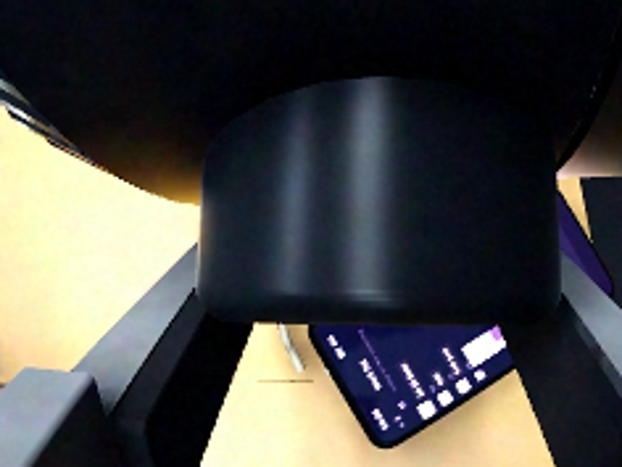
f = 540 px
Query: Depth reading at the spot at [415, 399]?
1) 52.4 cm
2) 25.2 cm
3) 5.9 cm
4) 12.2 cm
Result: 2) 25.2 cm
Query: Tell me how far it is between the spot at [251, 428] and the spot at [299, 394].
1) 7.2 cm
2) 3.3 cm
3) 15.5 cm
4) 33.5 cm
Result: 2) 3.3 cm
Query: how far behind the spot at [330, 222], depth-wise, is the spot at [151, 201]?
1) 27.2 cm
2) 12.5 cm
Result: 1) 27.2 cm
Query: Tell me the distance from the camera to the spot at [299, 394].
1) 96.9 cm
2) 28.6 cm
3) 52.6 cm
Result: 2) 28.6 cm
